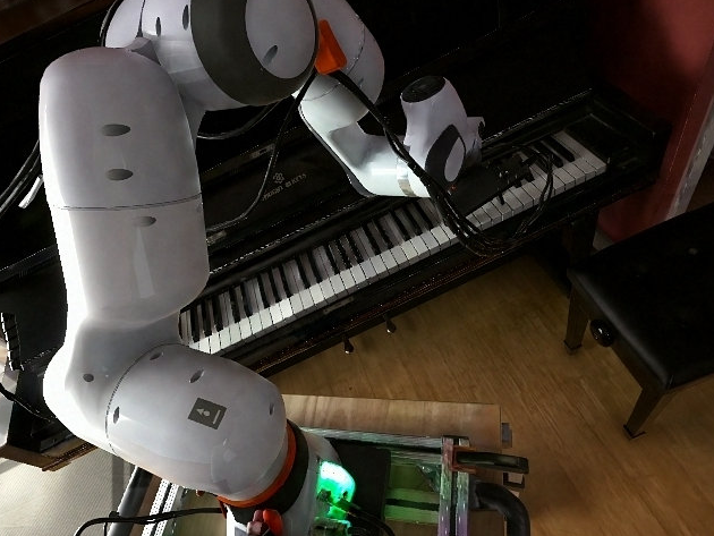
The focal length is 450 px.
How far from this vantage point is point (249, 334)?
0.926 m

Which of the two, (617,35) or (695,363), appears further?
(617,35)

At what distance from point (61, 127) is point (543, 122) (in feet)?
3.101

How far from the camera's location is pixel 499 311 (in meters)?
1.619

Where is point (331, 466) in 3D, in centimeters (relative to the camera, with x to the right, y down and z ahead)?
(-3.5, 27.1, 61.5)

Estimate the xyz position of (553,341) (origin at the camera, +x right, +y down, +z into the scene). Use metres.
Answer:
(0.656, 0.246, 1.501)

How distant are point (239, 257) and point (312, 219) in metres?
0.177

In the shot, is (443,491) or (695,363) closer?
(443,491)

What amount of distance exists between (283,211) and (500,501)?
2.134 feet

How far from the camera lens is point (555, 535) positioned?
1205mm

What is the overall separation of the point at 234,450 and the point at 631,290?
0.988 m

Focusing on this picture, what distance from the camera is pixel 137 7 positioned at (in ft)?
1.147

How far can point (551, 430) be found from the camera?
1.352 m

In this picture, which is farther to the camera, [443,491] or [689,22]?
[689,22]

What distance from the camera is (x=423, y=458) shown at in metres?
0.663

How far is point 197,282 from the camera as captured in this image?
372mm

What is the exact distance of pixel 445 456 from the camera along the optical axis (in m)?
0.656

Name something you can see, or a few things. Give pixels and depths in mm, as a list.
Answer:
- piano bench [632, 304]: 999 mm
